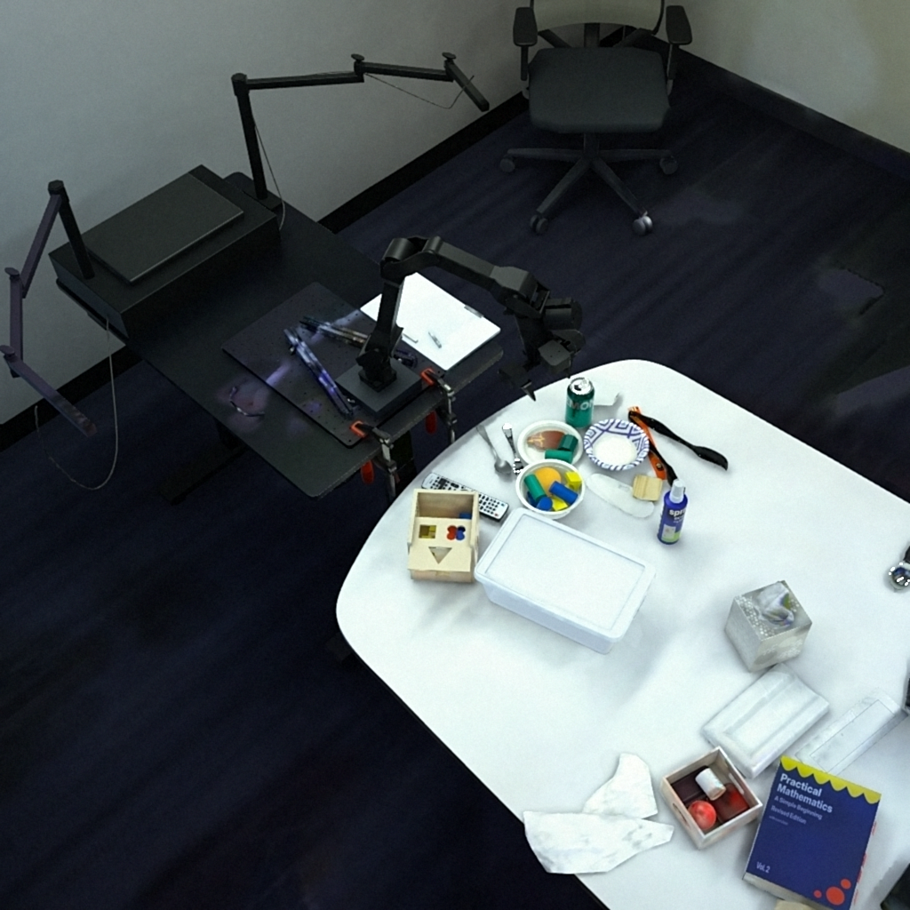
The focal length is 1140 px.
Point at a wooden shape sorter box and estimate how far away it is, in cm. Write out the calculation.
Position in the image: (442, 565)
Edge pixels: (441, 581), (445, 489)
Apparent span = √((445 - 441)² + (581 - 489)²) = 92 px
Physical span ≈ 19.8 cm
Depth = focal length × physical span / apparent span = 1140 × 19.8 / 92 = 245.3 cm
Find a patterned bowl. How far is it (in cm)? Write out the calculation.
Position in the image: (613, 435)
Edge pixels: (584, 444), (648, 444)
Apparent span = 648 - 584 = 64 px
Physical span ≈ 14.8 cm
Depth = focal length × physical span / apparent span = 1140 × 14.8 / 64 = 263.6 cm
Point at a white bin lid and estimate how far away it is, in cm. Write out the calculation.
Position in the image: (574, 583)
Edge pixels: (492, 540), (640, 607)
Apparent span = √((640 - 492)² + (607 - 540)²) = 162 px
Physical span ≈ 33.3 cm
Depth = focal length × physical span / apparent span = 1140 × 33.3 / 162 = 234.3 cm
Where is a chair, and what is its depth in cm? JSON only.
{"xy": [562, 93], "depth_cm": 400.0}
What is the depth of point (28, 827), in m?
2.90
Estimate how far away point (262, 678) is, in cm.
315.2
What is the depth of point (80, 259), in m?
2.70
